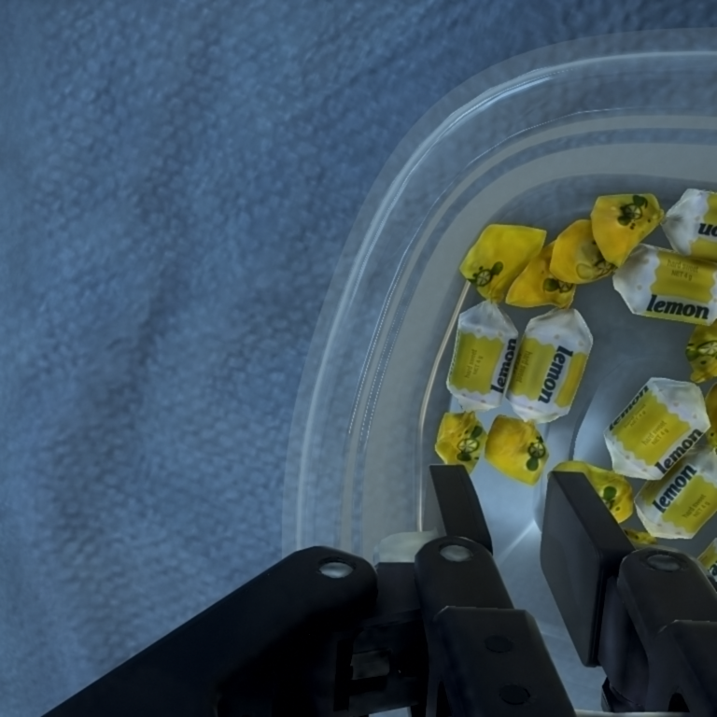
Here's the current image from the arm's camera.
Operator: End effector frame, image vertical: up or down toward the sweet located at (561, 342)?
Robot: Needs to go up.
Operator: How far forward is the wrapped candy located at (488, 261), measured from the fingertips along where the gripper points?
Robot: Approximately 1.4 inches.
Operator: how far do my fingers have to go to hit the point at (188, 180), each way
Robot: 2.8 inches left, 2.5 inches up and 2.0 inches forward from the fingertips.
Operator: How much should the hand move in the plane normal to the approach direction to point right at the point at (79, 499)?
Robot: Aligning the claw with the point at (79, 499) in the gripper frame takes 4.2 inches left and 0.8 inches down.
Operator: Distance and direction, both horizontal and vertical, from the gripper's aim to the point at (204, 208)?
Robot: Shift it 2.7 inches left and 2.3 inches up.
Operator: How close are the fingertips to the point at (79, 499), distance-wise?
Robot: About 4.8 inches.
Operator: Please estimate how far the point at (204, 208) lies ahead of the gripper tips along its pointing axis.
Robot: 1.9 inches.
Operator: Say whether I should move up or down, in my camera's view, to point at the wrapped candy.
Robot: In the picture, up.
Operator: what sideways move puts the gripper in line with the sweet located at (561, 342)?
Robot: It's 0.6 inches right.
